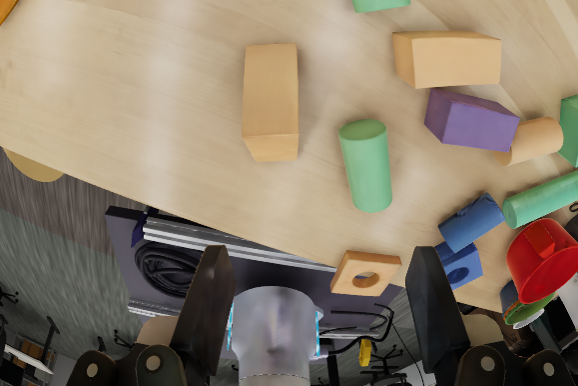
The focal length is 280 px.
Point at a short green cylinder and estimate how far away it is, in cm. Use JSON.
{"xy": [354, 141], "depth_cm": 19.7}
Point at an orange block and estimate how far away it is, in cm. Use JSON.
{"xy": [444, 47], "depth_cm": 14.6}
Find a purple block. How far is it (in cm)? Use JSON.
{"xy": [479, 125], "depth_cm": 18.8}
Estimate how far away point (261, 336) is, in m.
0.381
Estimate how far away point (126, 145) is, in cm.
20.8
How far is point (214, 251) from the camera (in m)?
0.083
